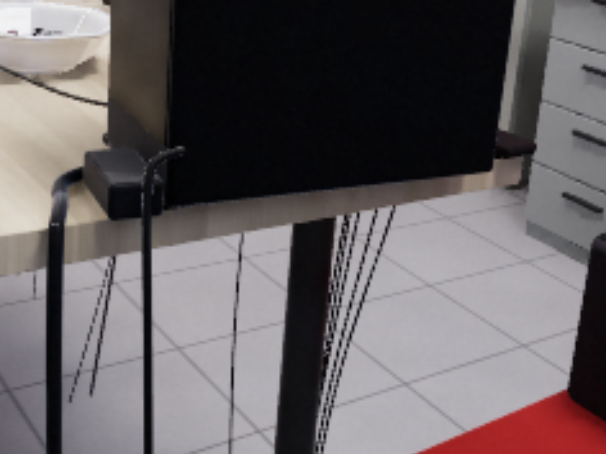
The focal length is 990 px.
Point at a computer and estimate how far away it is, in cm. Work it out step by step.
Location: (360, 67)
Endpoints: (110, 9), (508, 51)
Size in pixels = √((508 − 110)² + (51 − 9)²) = 400 px
Actual size ≈ 30.3 cm
Depth = focal length × actual size ÷ size in pixels = 990 × 30.3 ÷ 400 = 75.0 cm
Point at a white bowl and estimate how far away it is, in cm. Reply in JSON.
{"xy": [1, 50], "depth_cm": 92.6}
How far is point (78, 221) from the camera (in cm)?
63.9
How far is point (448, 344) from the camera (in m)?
2.07
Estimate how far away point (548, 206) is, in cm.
262.1
